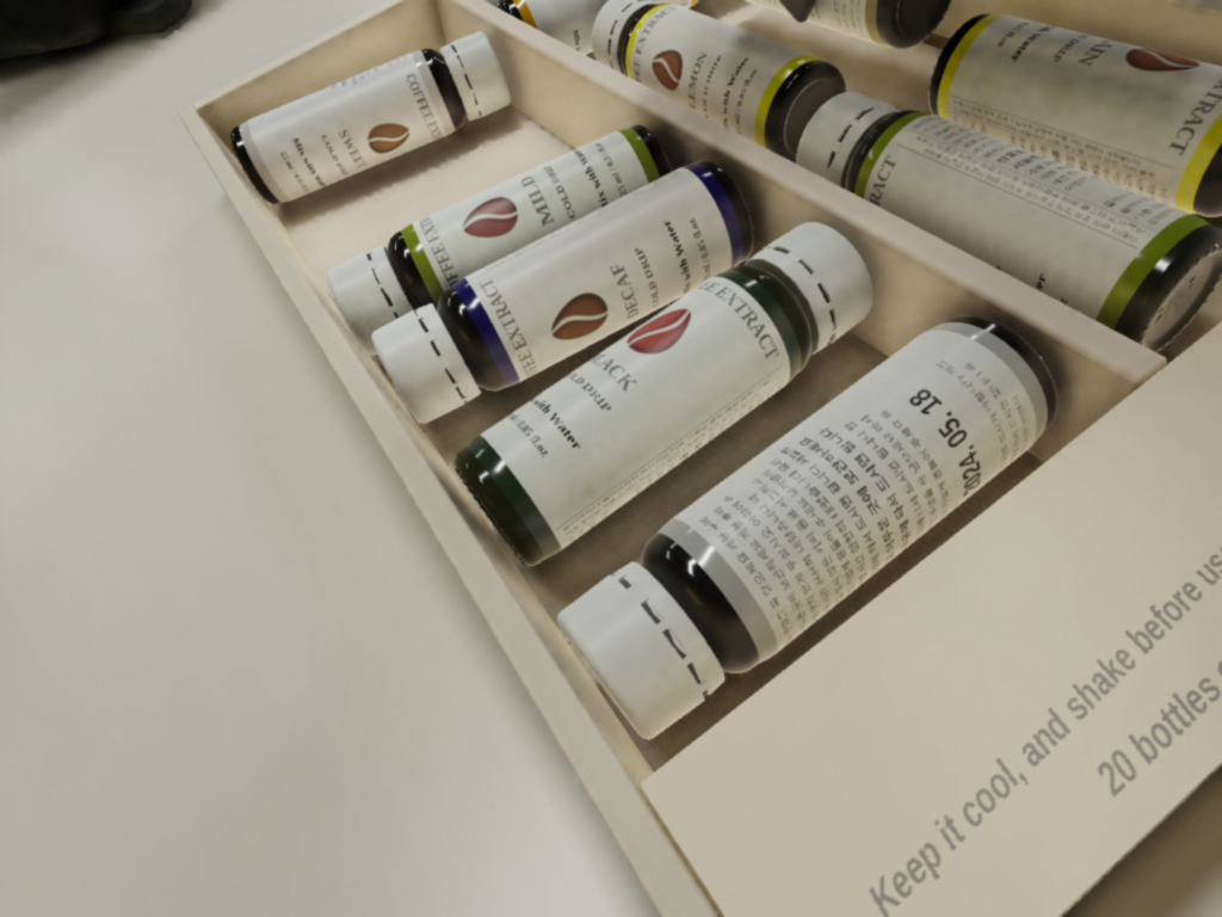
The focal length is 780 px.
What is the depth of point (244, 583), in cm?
15.4
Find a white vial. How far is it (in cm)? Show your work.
Pixel: (288, 148)
Endpoints: (244, 170), (454, 83)
Span in pixels = √((454 − 244)² + (170 − 83)²) = 227 px
Physical span ≈ 6.4 cm
Depth = focal length × physical span ÷ span in pixels = 780 × 6.4 ÷ 227 = 22.0 cm
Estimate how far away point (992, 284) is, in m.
0.123
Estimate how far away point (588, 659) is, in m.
0.101
